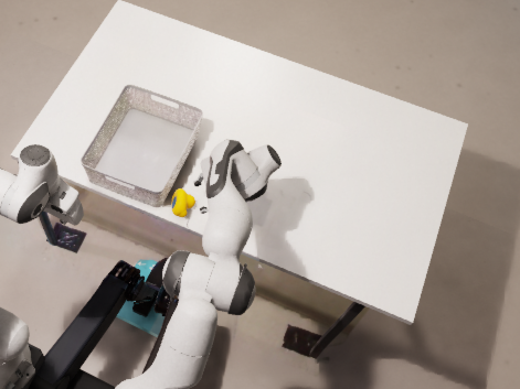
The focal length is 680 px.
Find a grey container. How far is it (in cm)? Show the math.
Pixel: (150, 162)
Endpoints: (116, 192), (164, 95)
Size in pixels = √((164 - 116)² + (192 - 95)²) = 108 px
True size ≈ 35.8 cm
Distance from the camera = focal length × true size / size in pixels = 680 × 35.8 / 108 = 225.4 cm
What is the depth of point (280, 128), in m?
2.330
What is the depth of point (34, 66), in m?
3.388
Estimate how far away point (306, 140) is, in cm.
230.8
